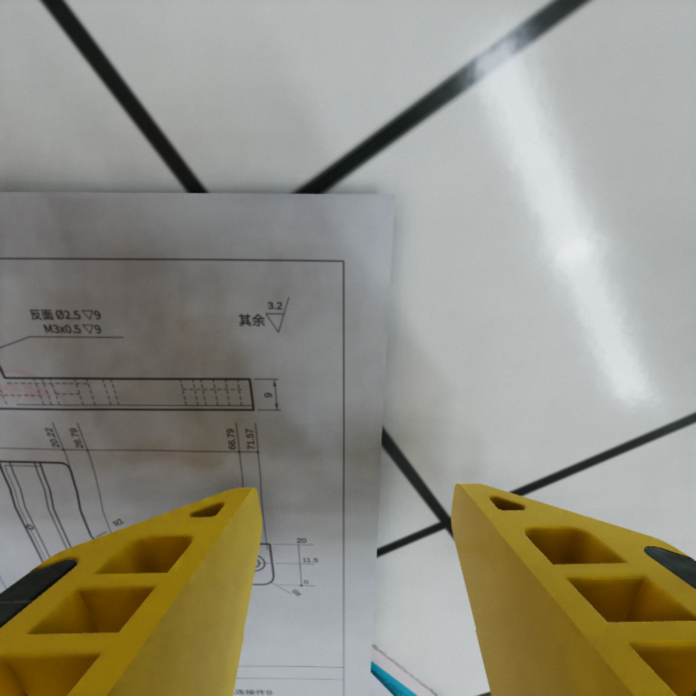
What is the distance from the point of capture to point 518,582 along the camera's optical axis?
57 millimetres

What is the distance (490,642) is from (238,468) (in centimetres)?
6.8

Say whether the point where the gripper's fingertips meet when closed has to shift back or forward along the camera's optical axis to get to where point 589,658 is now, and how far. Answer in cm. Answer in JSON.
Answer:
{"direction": "back", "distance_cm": 4.7}

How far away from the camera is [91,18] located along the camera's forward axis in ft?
0.211

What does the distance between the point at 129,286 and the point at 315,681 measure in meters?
0.158

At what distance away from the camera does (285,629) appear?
128 mm

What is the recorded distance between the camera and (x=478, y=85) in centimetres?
6.8

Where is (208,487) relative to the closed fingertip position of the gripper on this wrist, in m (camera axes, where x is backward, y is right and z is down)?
(-0.014, -0.041, 0.001)

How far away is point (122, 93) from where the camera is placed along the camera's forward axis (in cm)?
6.9

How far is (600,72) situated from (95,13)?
9.0cm

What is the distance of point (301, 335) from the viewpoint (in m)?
0.085

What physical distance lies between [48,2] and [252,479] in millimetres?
106

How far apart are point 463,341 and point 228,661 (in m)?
0.080

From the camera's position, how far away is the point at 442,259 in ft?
0.265

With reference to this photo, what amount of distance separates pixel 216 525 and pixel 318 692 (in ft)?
0.422

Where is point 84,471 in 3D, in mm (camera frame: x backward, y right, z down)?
(-102, -73, 34)

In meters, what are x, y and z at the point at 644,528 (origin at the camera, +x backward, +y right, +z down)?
(-0.114, 0.092, 0.056)

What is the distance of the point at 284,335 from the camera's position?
85mm

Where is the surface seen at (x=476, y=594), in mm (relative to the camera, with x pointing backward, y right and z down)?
(-75, 26, 50)

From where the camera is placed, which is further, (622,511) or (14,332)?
(622,511)

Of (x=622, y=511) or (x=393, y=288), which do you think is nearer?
(x=393, y=288)

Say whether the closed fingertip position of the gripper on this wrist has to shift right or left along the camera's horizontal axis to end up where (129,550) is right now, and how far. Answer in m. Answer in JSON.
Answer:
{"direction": "left", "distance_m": 0.039}

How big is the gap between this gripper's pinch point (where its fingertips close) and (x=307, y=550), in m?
0.036

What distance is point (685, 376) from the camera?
0.092 meters

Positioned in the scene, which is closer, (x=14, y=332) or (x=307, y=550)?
(x=14, y=332)
